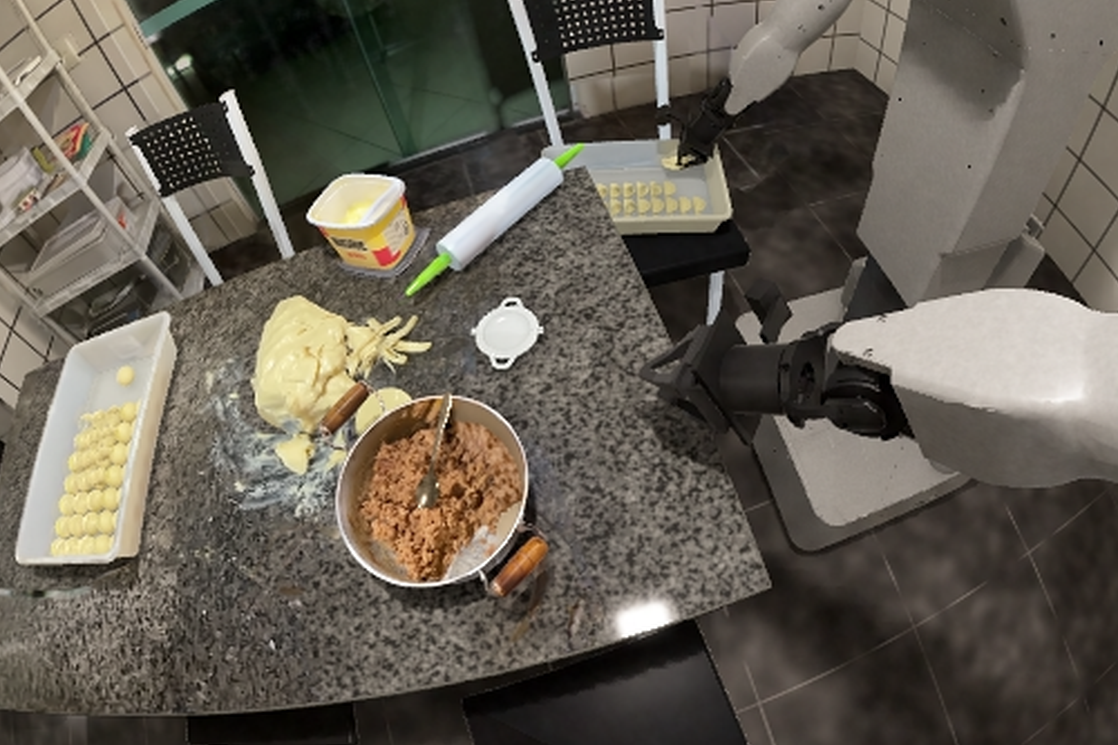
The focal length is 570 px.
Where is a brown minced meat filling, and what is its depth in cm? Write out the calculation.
Location: (437, 533)
Edges: (371, 554), (495, 436)
Span in the image = √((495 - 371)² + (554 - 436)²) = 171 px
Physical span ≈ 16.9 cm
Distance = focal length × physical span / span in the image = 570 × 16.9 / 171 = 56.3 cm
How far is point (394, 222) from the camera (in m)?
0.731
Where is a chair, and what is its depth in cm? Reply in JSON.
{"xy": [564, 737], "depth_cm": 67.7}
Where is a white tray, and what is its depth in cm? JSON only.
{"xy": [90, 376], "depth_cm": 77.1}
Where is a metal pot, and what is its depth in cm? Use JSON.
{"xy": [376, 432], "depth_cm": 54.9}
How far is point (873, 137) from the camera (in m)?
1.807
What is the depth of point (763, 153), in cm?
182.4
